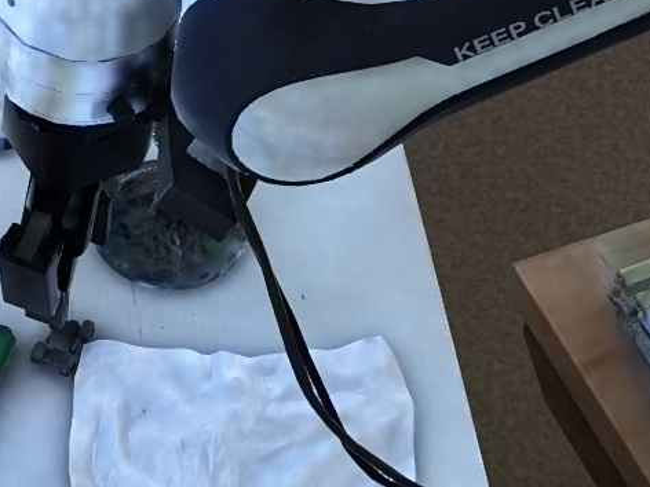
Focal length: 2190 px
Question: distance from the surface at x=587, y=7 to the tiny black buggy at x=66, y=340?
1: 0.29 meters 2: 0.11 meters 3: 0.47 meters 4: 0.18 meters
Answer: 3

Question: Could you estimate how far the tiny black buggy at x=66, y=340 is from the camera?
1: 5.34 meters 2: 11.07 meters 3: 1.24 meters 4: 2.58 meters
Answer: 3

Question: In three-dimensional space, how far apart are the surface at x=631, y=200 and the surface at x=369, y=91?
1: 1.90 meters 2: 1.06 meters
Answer: 1

